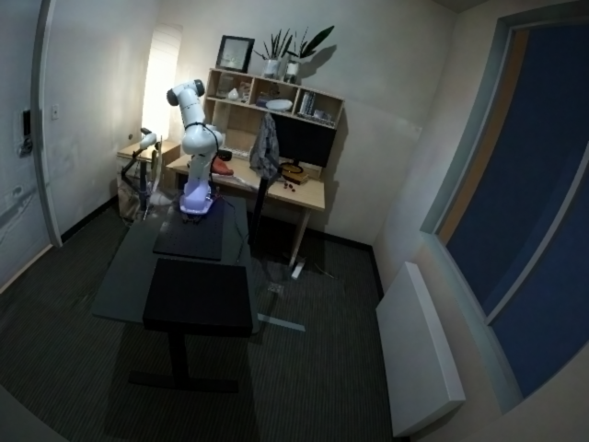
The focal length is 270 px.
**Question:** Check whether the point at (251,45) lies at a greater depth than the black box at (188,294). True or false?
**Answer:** True

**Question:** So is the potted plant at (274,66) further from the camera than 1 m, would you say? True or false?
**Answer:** True

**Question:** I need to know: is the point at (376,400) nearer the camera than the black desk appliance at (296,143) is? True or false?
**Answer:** True

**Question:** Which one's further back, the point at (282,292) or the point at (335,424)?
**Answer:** The point at (282,292)

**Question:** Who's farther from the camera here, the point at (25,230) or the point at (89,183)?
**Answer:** The point at (89,183)

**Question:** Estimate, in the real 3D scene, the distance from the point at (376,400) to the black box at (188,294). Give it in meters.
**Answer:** Roughly 1.40 m

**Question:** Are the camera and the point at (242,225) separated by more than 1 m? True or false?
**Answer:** True

